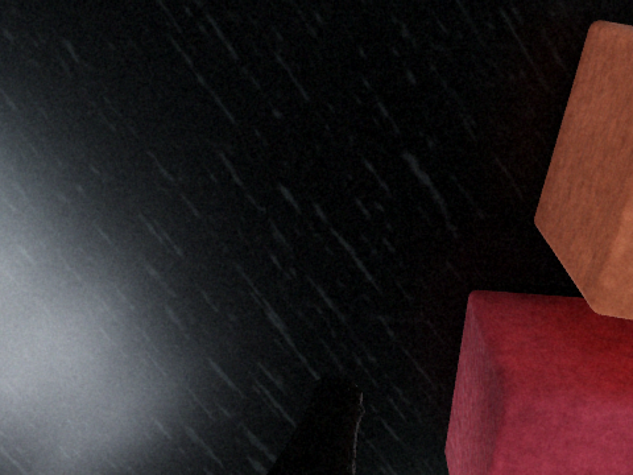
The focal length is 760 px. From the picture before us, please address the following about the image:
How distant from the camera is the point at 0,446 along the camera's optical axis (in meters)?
0.154

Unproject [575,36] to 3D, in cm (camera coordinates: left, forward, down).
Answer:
(-4.1, 12.1, -3.2)

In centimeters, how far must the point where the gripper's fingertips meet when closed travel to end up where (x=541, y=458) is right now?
1.5

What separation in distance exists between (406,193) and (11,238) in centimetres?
7.1

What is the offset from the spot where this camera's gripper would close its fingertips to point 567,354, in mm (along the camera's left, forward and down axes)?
(2, -5, -14)

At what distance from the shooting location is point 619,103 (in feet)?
0.336

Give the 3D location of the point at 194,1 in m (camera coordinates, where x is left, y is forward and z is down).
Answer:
(0.019, 0.121, -0.037)

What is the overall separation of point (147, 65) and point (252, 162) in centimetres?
2.3

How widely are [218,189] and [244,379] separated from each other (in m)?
0.038

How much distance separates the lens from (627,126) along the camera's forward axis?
3.89 inches

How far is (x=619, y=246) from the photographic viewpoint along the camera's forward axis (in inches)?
3.81

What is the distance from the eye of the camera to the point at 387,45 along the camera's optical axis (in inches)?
4.83

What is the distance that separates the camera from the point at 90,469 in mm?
155

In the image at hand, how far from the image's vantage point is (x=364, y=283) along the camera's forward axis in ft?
0.453

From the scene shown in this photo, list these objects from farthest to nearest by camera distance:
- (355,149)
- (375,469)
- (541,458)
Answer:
1. (375,469)
2. (355,149)
3. (541,458)

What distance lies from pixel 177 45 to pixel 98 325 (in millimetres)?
54

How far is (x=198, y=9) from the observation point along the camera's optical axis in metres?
0.122

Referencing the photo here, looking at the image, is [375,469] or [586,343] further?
[375,469]

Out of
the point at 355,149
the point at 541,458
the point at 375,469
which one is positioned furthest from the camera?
the point at 375,469

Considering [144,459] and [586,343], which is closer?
[586,343]

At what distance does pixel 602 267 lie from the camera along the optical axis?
0.099 metres

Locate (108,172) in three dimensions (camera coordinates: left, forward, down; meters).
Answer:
(0.036, 0.132, -0.011)

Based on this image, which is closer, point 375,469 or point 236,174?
point 236,174

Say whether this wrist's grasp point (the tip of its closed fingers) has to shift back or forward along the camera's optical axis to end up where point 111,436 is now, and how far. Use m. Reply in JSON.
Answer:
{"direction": "forward", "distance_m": 0.031}

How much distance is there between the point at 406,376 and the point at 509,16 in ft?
0.221

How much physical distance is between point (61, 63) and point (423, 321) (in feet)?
0.253
